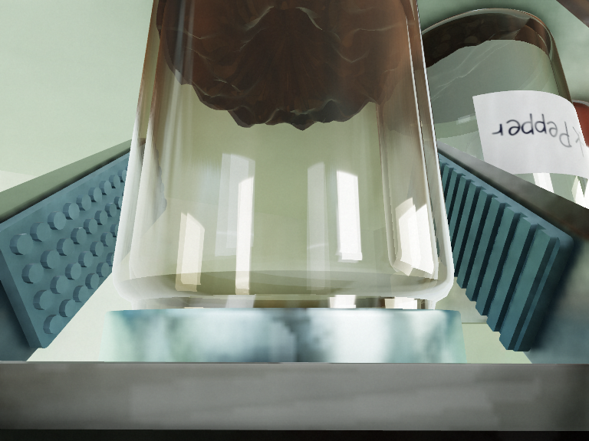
Prompt: What depth would a depth sensor at the camera report for pixel (x=96, y=200)?
Response: ~68 millimetres.

Prompt: Verify: pixel (x=582, y=92) has smaller depth from the camera than pixel (x=17, y=31). True or false?
Response: False.

Prompt: Work out which of pixel (x=110, y=177) and pixel (x=9, y=59) is closer to the camera.
Response: Pixel (x=110, y=177).

